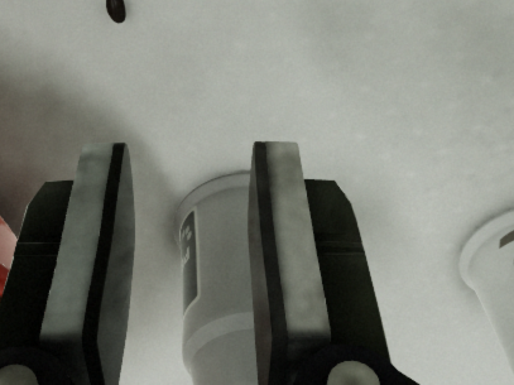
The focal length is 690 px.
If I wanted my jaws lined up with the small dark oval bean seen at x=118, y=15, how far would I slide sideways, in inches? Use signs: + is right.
-0.8

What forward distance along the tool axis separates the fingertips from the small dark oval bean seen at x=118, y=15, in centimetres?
7.2

